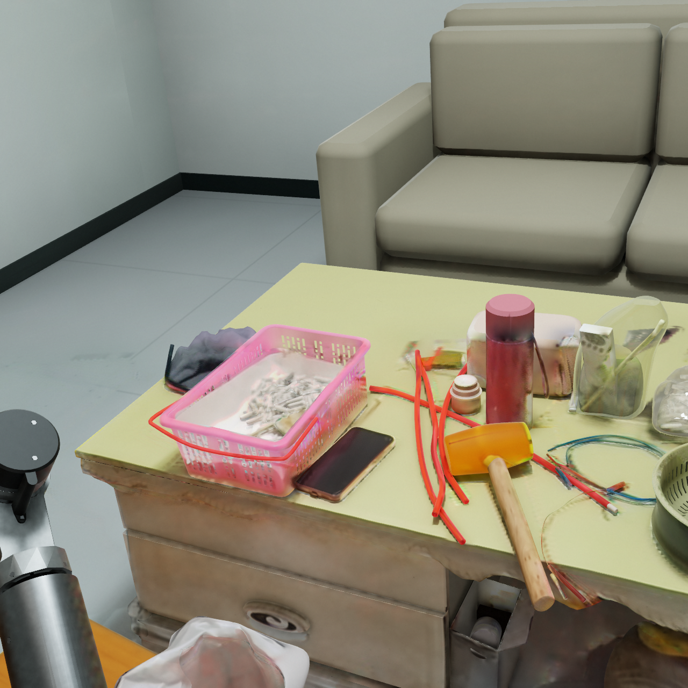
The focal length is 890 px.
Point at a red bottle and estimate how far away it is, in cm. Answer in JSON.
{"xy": [517, 379], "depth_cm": 132.1}
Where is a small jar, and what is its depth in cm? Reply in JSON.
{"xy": [473, 399], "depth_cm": 141.1}
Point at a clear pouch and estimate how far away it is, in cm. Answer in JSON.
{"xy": [606, 351], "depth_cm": 131.9}
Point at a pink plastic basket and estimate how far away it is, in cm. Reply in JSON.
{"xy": [215, 426], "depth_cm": 138.5}
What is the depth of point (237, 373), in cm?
144.0
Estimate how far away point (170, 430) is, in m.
1.458
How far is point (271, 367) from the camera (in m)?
1.525
